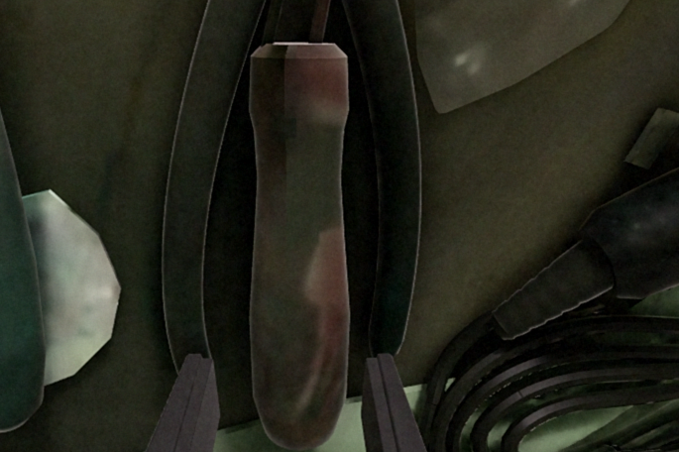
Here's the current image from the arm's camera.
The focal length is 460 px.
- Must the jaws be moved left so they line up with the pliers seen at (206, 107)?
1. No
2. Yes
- 2
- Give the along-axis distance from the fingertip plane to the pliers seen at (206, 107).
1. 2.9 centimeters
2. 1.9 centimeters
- 2
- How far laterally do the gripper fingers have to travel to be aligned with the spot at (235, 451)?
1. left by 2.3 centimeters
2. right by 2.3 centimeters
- 1
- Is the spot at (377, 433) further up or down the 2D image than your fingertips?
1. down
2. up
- 1
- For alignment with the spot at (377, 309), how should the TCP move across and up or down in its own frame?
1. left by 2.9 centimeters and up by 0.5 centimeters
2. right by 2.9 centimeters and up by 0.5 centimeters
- 2
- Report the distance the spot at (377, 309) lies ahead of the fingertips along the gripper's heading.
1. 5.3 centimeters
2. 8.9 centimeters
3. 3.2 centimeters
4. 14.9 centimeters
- 3
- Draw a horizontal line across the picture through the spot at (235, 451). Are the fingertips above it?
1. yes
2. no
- 1
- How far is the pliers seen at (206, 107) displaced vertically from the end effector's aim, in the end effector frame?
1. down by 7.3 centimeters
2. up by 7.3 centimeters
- 2
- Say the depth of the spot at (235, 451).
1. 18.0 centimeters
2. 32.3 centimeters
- 1
